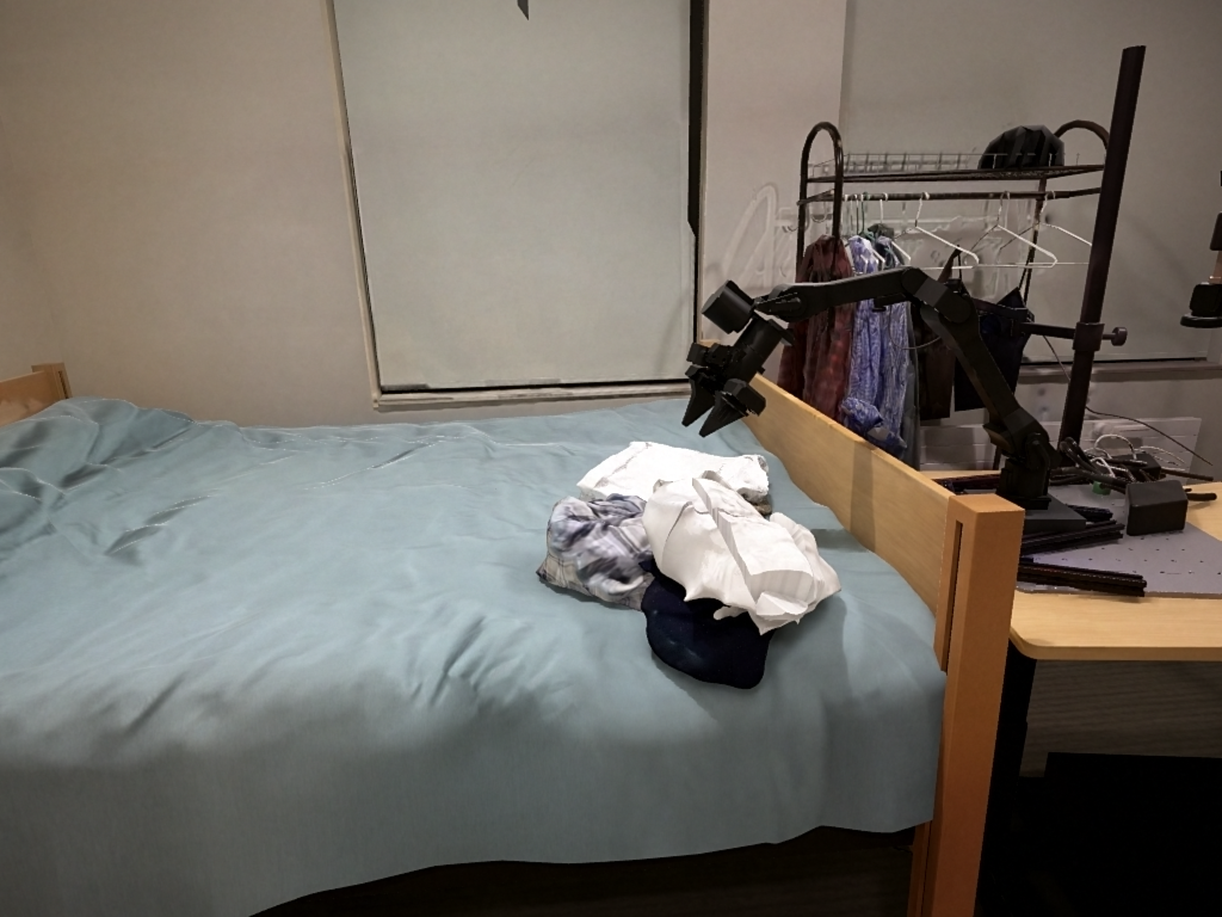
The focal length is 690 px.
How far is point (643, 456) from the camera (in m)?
1.507
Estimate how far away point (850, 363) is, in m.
2.326
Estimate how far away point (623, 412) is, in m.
2.207
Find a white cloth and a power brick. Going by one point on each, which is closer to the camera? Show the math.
White cloth: pixel (679, 530), depth ~ 92.6 cm
Power brick: pixel (1149, 503), depth ~ 116.5 cm
Compare the depths: 92.6 < 116.5
Closer to the camera: white cloth
